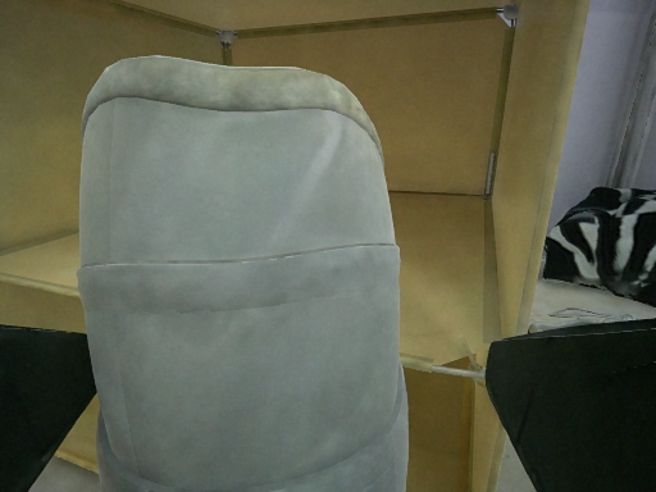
Query: If I'm looking through this camera, how far away is the spot at pixel (456, 414), in inches? Tell me briefly.
Result: About 13.2 inches from the camera.
Query: Camera-to-spot at pixel (417, 40) range, in inches? Tell me briefly.
Result: Roughly 17.2 inches from the viewpoint.
Query: Please tell me the depth of the spot at pixel (491, 484) as seen from the camera. Answer in inches. Tell me briefly.
Result: 6.5 inches or so.
Query: Which sits further from the lens, the spot at pixel (314, 126) or the spot at pixel (253, 60)? Tell me briefly.
Result: It's the spot at pixel (253, 60).
